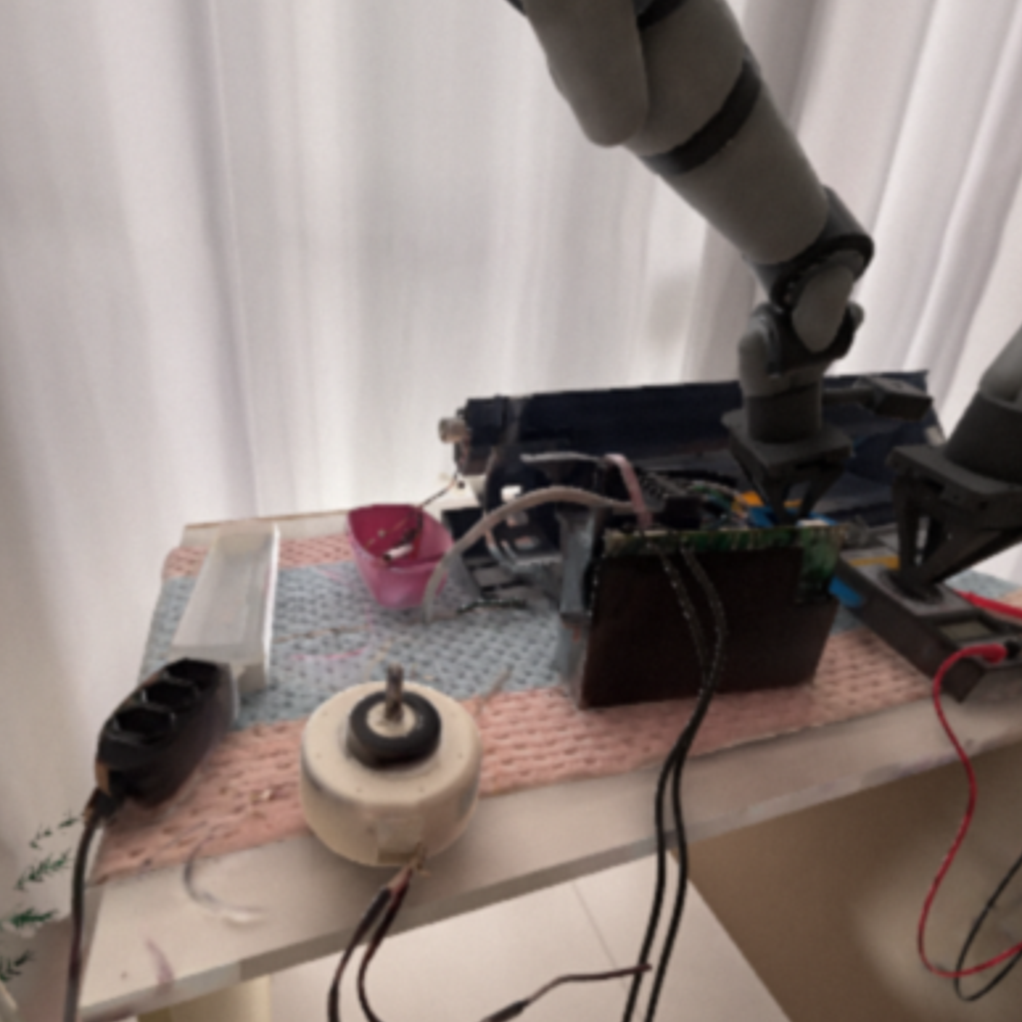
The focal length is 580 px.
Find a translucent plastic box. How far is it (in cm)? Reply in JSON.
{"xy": [238, 582], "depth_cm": 44.7}
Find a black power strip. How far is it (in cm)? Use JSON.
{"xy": [180, 716], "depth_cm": 31.3}
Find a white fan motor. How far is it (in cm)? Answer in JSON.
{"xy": [381, 764], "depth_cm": 26.3}
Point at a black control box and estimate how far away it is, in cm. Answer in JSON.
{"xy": [709, 611], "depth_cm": 36.4}
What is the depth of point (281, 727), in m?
0.359
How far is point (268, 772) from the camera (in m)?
0.326
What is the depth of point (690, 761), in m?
0.346
